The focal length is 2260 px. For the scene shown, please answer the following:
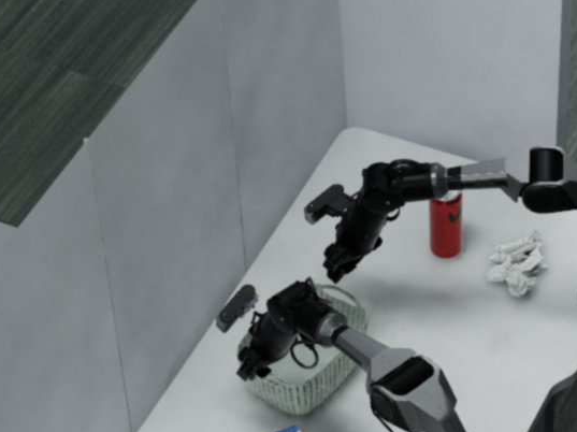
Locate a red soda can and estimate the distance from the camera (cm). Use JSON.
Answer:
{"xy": [448, 212], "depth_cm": 380.6}

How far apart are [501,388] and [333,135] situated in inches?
26.00

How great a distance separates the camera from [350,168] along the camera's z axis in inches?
160.19

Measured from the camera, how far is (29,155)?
5.237 m

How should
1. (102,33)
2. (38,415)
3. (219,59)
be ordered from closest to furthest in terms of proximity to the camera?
1. (38,415)
2. (219,59)
3. (102,33)

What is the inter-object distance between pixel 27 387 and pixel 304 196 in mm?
921

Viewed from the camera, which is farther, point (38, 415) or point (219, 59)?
point (219, 59)

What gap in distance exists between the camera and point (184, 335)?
372.6 centimetres

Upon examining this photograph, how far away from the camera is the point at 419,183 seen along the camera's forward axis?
348.5 cm

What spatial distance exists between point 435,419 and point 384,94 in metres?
1.031

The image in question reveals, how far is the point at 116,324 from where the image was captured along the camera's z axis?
3466 mm

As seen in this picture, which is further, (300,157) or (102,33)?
(102,33)

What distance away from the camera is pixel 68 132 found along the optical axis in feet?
17.339

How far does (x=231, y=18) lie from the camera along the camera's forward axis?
3540 millimetres

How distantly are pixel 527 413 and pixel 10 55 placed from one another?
7.369 ft

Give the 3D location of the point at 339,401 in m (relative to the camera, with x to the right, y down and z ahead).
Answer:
(0.082, 0.302, 3.681)

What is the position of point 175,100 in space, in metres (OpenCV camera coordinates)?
(-0.170, -0.175, 3.434)

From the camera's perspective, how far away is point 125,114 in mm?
3287
